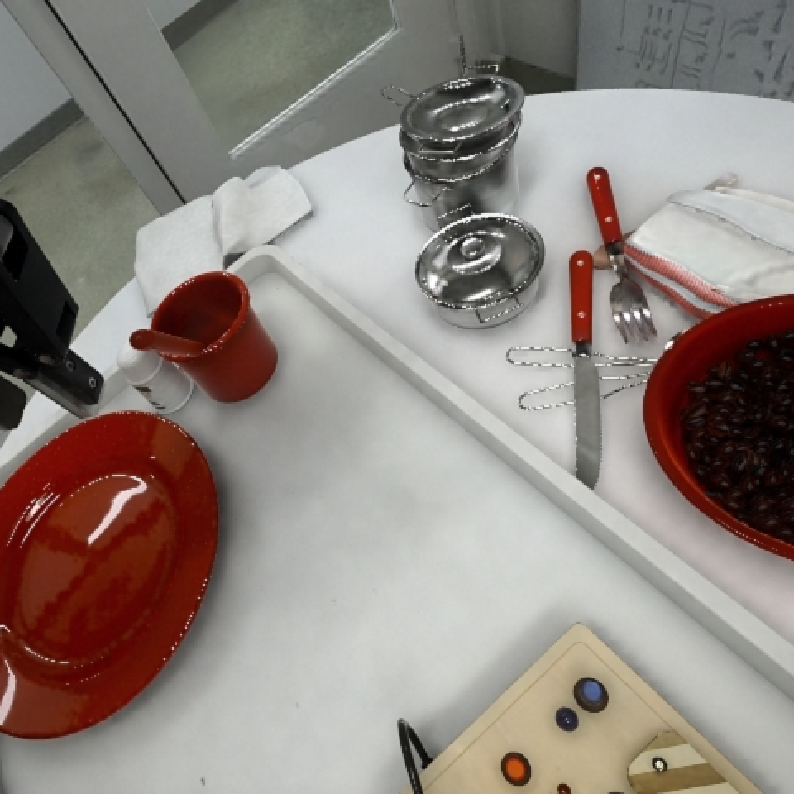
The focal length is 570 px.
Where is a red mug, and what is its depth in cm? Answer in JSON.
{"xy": [215, 308], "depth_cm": 51.7}
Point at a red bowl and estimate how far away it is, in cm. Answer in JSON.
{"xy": [773, 313], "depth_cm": 33.7}
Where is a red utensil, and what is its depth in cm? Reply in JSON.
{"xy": [164, 344], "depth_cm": 38.1}
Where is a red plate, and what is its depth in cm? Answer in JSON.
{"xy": [30, 604], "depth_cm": 47.7}
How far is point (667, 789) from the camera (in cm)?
25.6
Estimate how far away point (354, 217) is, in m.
0.592
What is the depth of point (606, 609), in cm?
33.0
